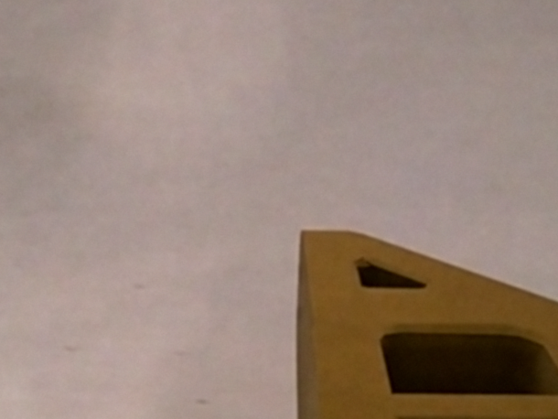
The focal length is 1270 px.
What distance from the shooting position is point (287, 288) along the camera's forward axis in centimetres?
21.6

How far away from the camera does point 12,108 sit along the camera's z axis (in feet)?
0.584

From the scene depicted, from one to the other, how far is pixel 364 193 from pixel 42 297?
0.060 m

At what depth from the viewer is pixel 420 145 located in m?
0.187

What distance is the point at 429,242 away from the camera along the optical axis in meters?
0.207

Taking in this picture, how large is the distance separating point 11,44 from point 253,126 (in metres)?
0.037

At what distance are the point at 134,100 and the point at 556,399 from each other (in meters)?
0.113

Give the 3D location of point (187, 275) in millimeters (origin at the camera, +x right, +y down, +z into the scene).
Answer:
(-15, 11, 213)

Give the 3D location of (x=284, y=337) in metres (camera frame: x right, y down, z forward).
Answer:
(0.001, 0.023, 0.229)

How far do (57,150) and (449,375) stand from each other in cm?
11.1

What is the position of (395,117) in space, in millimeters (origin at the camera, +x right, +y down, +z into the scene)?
(17, -13, 182)

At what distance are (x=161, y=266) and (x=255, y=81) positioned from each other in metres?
0.047

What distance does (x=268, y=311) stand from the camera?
0.222 metres

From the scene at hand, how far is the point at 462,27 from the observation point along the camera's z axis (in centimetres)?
16.8

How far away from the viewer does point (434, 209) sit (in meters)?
0.200

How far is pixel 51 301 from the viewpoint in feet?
0.714

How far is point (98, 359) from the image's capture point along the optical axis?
0.765ft
